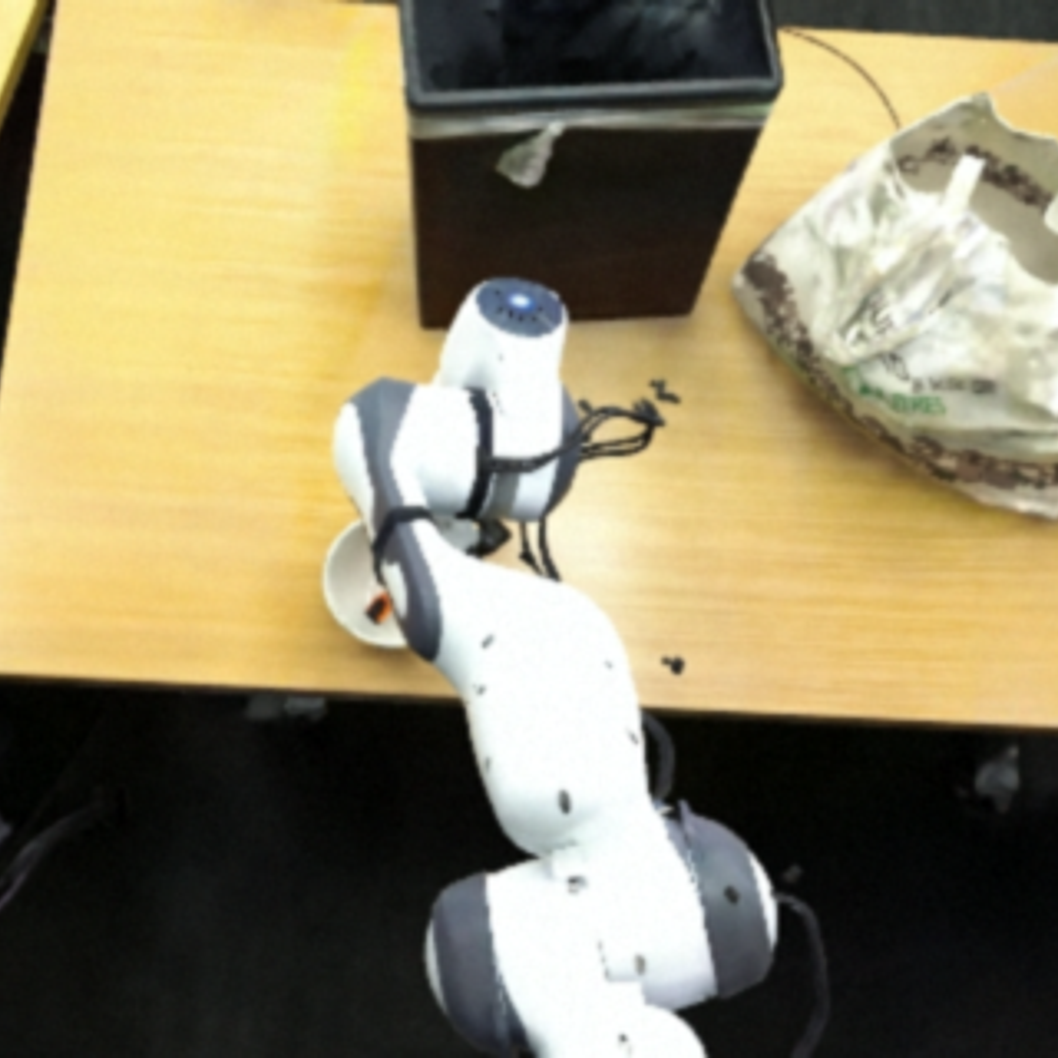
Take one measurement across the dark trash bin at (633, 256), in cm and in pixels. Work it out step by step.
Real size ≈ 28.4 cm
Edges: (413, 231), (727, 218)
Apparent size = √((727 - 413)² + (231 - 218)²) = 314 px
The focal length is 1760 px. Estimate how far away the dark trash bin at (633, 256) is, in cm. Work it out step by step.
Depth = focal length · real size / apparent size = 1760 · 28.4 / 314 = 159.2 cm
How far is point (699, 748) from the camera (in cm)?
238.1
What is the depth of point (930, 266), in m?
1.596
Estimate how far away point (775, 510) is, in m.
1.712
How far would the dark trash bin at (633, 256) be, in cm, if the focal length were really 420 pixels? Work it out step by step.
Depth = focal length · real size / apparent size = 420 · 28.4 / 314 = 38.0 cm
